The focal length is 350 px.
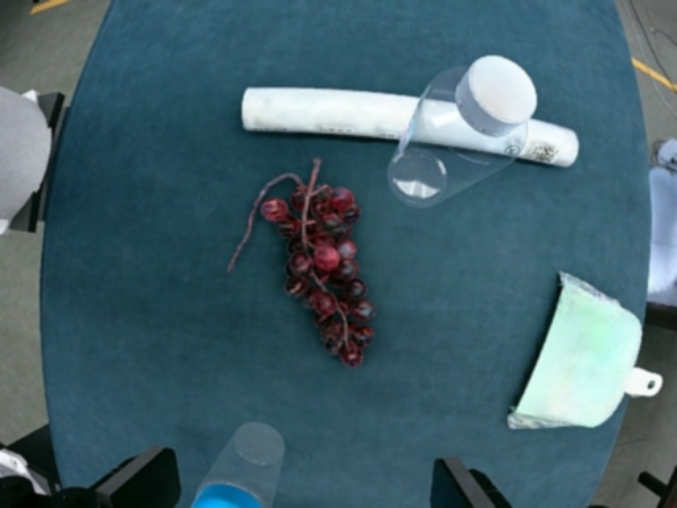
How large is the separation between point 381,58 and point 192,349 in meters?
0.33

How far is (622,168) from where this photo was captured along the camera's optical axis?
0.30 m

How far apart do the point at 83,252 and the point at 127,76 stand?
197mm

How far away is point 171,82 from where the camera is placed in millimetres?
297

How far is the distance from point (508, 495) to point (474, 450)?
9.1 cm

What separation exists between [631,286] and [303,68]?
0.43 meters

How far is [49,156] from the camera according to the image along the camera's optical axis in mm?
297

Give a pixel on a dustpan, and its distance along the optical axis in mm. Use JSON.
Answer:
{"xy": [575, 368], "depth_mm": 268}

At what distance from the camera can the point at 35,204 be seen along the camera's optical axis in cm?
28.8

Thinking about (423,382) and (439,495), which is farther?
(423,382)

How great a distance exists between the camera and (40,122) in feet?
0.90

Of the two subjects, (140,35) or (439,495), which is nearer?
(439,495)

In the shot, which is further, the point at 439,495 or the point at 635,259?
the point at 635,259

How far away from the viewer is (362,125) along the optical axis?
0.866ft

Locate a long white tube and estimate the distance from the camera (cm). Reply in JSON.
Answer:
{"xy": [336, 107], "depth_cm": 25.7}

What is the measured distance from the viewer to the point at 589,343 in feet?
0.88

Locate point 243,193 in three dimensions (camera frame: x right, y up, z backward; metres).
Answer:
(-0.083, 0.053, -0.294)

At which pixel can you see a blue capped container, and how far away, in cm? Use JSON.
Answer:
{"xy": [243, 468], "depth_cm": 20.6}

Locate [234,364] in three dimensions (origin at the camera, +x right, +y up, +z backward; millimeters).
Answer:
(-93, -99, -291)

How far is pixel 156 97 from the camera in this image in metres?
0.30
